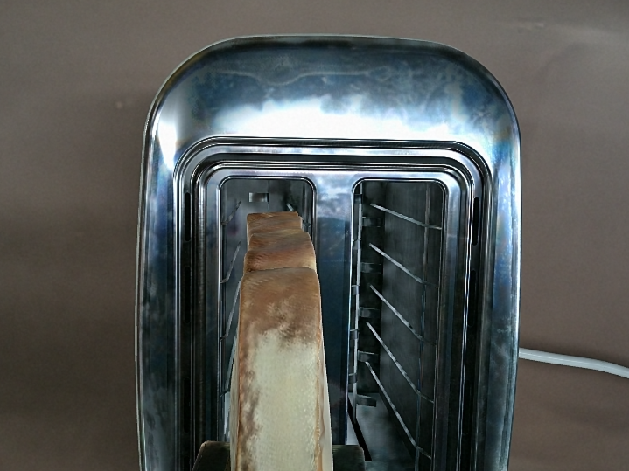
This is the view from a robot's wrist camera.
Point (23, 162) sits 16.9 inches from the camera.
In camera coordinates, point (367, 367) has a depth of 17.0 inches.
Going straight from point (367, 367) to point (252, 453) covers 12.5 inches.
As far as I can tell, point (252, 453) is 4.7 inches from the camera.
Between point (84, 200) and point (206, 205), the lens is nearest to point (206, 205).
Checking point (491, 414) against point (527, 203), the one with less depth is point (491, 414).
